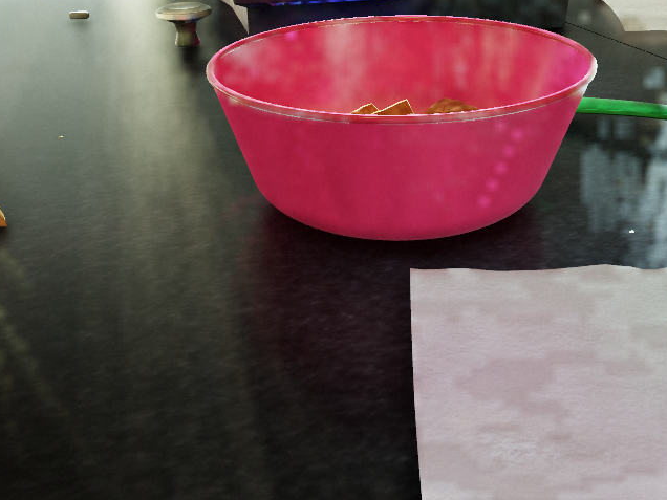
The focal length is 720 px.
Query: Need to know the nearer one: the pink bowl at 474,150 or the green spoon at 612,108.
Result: the pink bowl
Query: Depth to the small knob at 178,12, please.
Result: 417 millimeters
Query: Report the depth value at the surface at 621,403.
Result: 147 millimeters
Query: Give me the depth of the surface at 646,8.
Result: 477 millimeters
